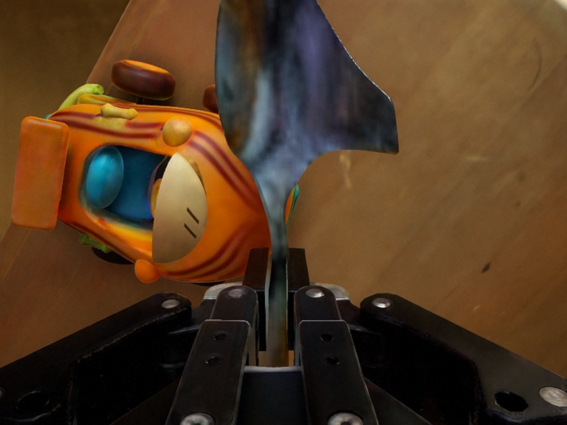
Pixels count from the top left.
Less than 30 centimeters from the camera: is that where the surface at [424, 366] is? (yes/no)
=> yes
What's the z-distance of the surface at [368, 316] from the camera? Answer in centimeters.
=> 12.9 centimeters
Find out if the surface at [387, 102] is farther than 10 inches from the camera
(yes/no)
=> no
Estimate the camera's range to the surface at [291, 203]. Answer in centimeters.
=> 23.3 centimeters
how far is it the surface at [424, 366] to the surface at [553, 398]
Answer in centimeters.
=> 3.6 centimeters
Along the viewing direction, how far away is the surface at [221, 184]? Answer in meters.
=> 0.191 meters
